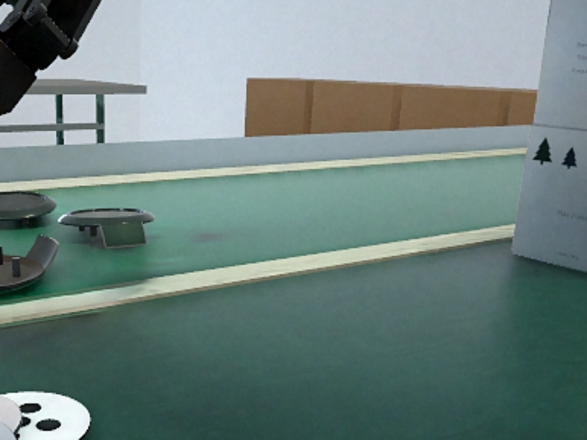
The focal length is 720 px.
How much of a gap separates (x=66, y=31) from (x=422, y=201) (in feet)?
2.255

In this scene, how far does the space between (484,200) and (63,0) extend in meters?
0.744

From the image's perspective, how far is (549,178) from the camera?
2.085 ft

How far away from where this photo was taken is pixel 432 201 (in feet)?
2.946

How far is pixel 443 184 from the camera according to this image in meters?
1.030

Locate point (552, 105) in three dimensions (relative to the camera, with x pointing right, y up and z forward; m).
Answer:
(0.202, 0.088, 0.628)

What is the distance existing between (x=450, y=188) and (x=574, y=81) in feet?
1.309

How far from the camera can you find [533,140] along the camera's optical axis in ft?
2.112

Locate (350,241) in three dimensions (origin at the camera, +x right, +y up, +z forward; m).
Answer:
(0.049, -0.021, 0.674)

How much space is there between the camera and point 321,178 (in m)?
1.036

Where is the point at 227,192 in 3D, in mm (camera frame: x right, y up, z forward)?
(-83, 33, 893)

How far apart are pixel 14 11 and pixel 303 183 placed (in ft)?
2.498

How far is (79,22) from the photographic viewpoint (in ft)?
0.788

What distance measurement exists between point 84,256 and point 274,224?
0.218 meters

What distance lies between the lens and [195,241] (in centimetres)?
64.0

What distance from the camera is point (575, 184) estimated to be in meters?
0.620

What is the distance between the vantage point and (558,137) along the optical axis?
627 mm

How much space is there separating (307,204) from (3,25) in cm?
61.8
